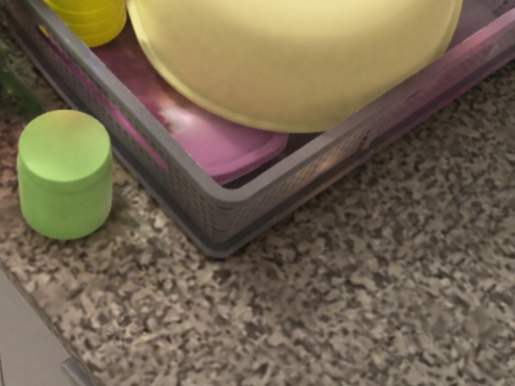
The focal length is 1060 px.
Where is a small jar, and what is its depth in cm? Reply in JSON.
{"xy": [57, 198], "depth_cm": 80.9}
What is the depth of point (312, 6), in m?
0.795
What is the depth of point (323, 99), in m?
0.851
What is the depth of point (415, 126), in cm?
98.2
